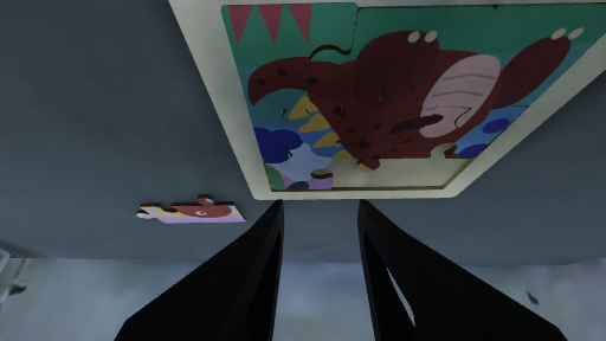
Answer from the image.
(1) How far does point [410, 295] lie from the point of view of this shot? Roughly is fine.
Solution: 0.06 m
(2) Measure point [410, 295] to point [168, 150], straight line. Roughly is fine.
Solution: 0.10 m
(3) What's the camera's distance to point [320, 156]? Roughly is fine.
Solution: 0.10 m
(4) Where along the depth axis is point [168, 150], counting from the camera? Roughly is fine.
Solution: 0.11 m
